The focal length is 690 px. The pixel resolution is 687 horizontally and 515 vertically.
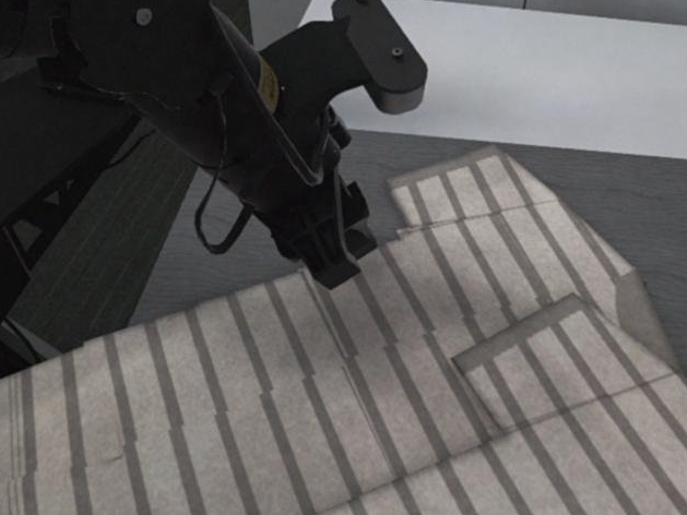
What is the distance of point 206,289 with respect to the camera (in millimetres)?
464

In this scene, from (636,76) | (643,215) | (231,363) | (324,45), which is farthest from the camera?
(636,76)

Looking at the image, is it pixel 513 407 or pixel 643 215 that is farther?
pixel 643 215

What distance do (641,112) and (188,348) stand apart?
576 mm

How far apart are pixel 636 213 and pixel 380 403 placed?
0.824ft

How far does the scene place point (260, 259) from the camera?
1.581 feet

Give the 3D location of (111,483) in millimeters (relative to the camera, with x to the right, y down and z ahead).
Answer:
(-124, 121, 369)

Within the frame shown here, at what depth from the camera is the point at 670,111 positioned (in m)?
0.76

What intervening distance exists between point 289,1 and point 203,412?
783 millimetres

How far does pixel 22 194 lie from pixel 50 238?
5.4cm

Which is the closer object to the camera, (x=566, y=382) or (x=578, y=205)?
(x=566, y=382)

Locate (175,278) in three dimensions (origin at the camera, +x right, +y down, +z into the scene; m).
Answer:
(-0.115, 0.015, 0.470)

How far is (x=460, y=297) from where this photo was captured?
452 millimetres

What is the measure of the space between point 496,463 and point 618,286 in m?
0.16

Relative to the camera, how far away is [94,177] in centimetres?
69.2

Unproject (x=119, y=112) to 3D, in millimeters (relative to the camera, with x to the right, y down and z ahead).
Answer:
(-226, -146, 697)

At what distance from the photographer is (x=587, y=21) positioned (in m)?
0.88

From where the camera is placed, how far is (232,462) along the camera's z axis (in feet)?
1.24

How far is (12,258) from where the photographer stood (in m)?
0.62

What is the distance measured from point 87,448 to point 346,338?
0.16 m

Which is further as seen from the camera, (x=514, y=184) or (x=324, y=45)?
(x=514, y=184)

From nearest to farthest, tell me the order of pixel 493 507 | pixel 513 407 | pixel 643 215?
pixel 493 507
pixel 513 407
pixel 643 215

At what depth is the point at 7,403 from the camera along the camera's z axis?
16.26 inches
